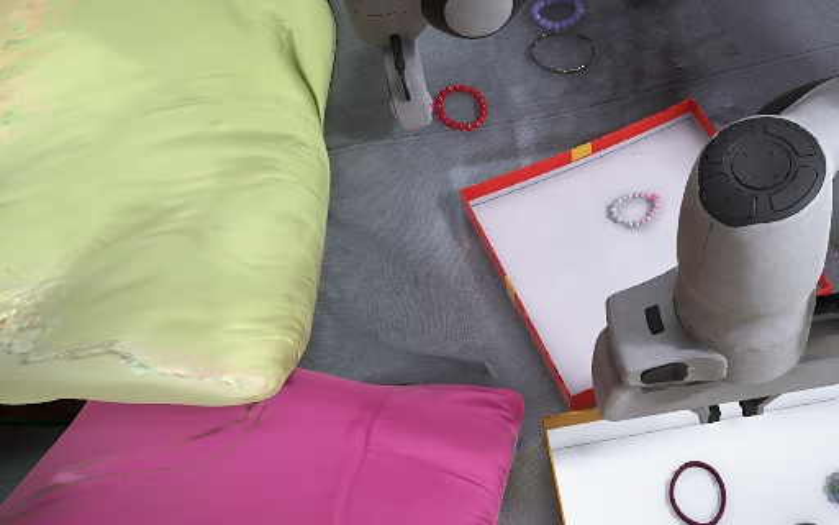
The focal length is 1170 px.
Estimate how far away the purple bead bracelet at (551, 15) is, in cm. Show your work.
Physical size ≈ 5.6 cm
Opposite edges: (530, 15), (579, 15)
Size in pixels = 579 - 530 = 49 px
Distance from the camera = focal length * physical size / size in pixels = 1170 * 5.6 / 49 = 133.7 cm
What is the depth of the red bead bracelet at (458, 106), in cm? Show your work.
Physical size ≈ 6.1 cm
Opposite edges: (436, 102), (488, 113)
Size in pixels = sqrt((488 - 436)^2 + (113 - 102)^2) = 53 px
Distance from the camera = focal length * physical size / size in pixels = 1170 * 6.1 / 53 = 134.7 cm
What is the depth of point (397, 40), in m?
1.19
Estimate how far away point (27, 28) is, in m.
1.40
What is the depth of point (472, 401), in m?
1.04
